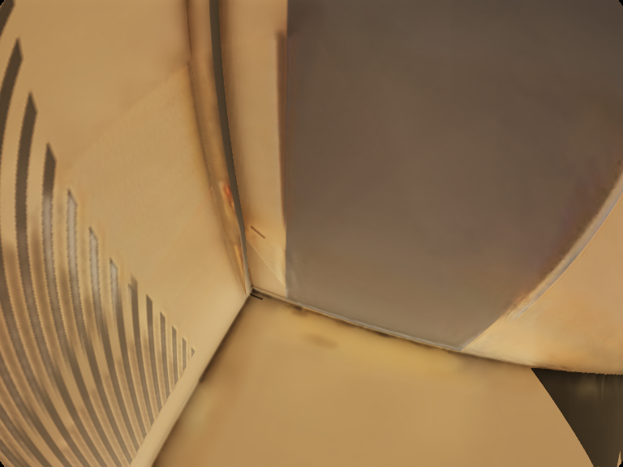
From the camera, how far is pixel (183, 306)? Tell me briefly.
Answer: Estimated at 13 cm.
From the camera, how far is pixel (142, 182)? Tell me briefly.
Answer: Estimated at 8 cm.
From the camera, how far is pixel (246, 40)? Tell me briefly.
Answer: Estimated at 9 cm.
